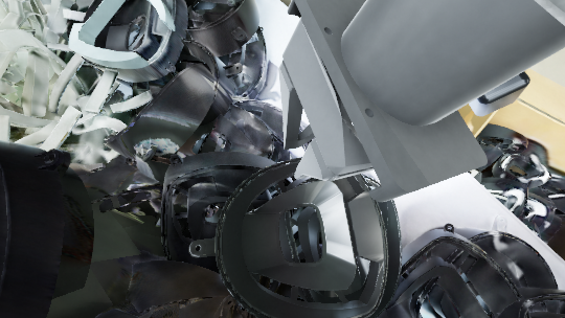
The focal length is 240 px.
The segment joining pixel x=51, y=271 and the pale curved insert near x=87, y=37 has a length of 0.28 metres.
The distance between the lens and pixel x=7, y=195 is 0.10 metres.
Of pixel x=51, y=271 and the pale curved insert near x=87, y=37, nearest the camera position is pixel x=51, y=271.
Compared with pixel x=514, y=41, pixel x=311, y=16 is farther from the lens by 0.04 metres.
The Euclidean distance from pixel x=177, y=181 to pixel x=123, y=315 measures 0.09 metres.
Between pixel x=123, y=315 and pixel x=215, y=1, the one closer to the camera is pixel x=123, y=315.
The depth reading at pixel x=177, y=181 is 0.20 metres.
